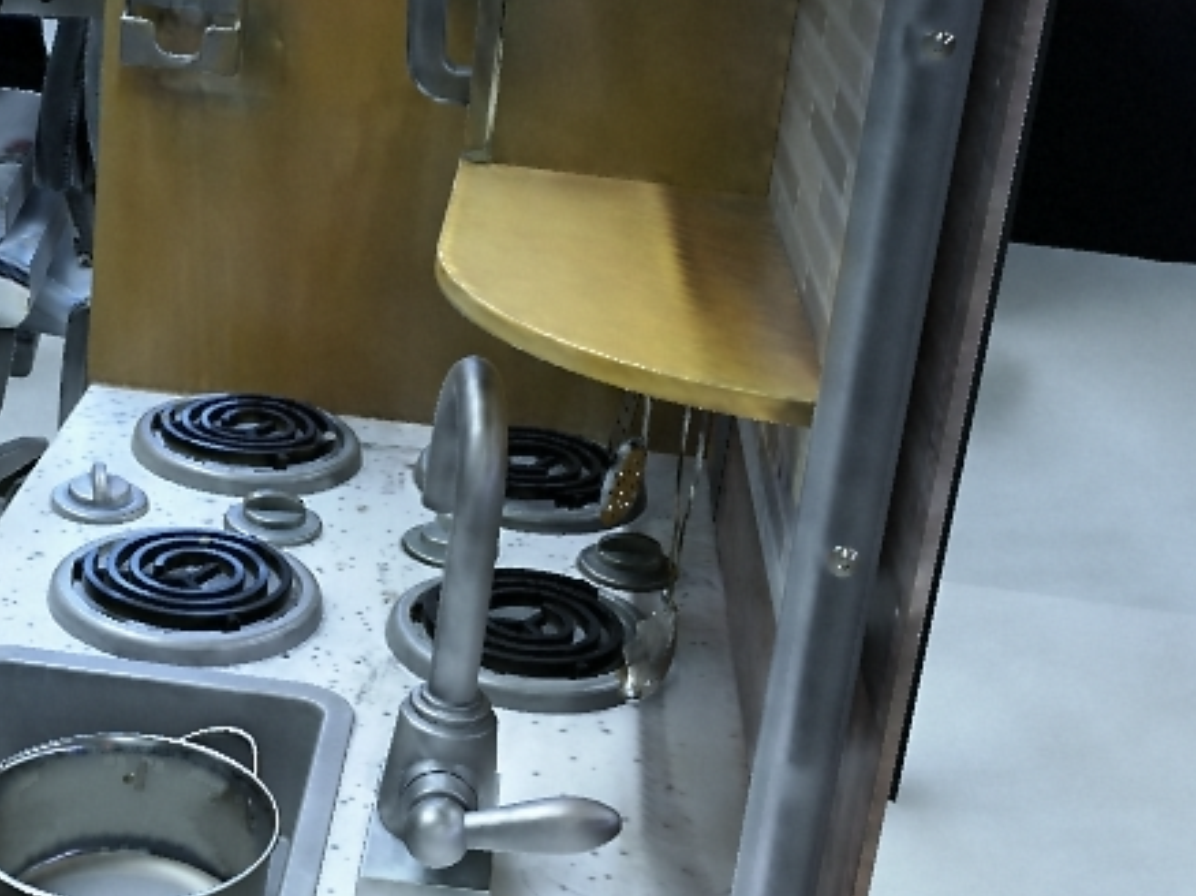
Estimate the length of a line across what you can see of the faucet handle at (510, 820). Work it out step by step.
Real size ≈ 8.1 cm
Opposite edges: (401, 820), (622, 820)
Size in the image = 622 − 401 = 221 px
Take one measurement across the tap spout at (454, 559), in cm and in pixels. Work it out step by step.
Real size ≈ 13.1 cm
Opposite edges: (437, 699), (480, 358)
Size in the image = √((480 − 437)² + (699 − 358)²) = 344 px
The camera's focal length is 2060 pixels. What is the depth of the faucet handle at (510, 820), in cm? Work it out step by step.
Distance = focal length × real size ÷ size in the image = 2060 × 8.1 ÷ 221 = 75.5 cm
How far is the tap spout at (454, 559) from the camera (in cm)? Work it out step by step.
Distance = focal length × real size ÷ size in the image = 2060 × 13.1 ÷ 344 = 78.4 cm
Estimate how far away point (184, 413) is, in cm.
120.4
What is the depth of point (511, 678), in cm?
94.6
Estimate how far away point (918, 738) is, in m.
2.126
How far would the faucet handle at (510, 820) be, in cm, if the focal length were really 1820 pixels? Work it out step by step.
Distance = focal length × real size ÷ size in the image = 1820 × 8.1 ÷ 221 = 66.7 cm
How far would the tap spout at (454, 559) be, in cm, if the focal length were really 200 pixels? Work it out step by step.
Distance = focal length × real size ÷ size in the image = 200 × 13.1 ÷ 344 = 7.6 cm
